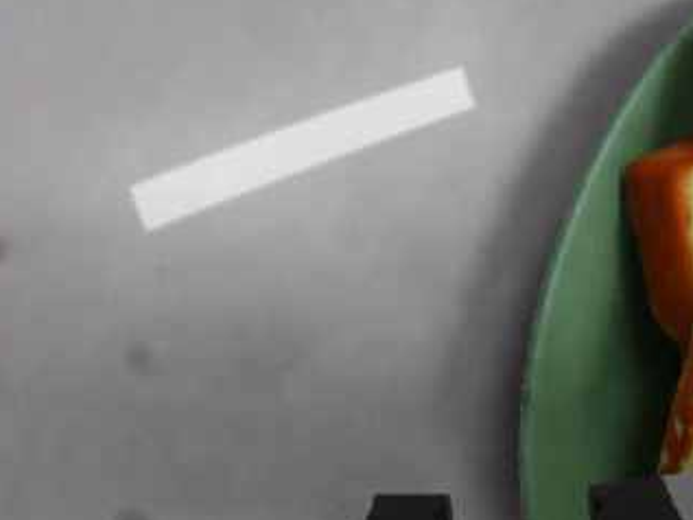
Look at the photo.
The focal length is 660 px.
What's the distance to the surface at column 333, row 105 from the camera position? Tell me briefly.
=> 4 in or so.
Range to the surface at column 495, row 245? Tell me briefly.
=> Somewhere near 5 in.
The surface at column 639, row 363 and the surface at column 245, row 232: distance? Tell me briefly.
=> About 3 in, straight-line.
